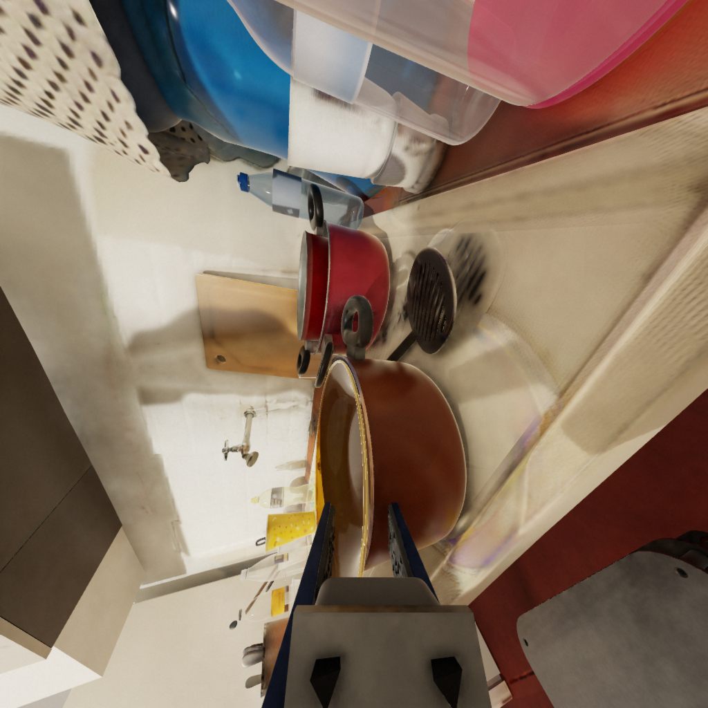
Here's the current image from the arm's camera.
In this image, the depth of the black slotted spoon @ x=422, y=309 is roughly 0.217 m.
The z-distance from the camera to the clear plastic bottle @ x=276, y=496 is 0.729 m.
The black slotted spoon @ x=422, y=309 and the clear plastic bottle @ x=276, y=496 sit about 0.832 m from each other.
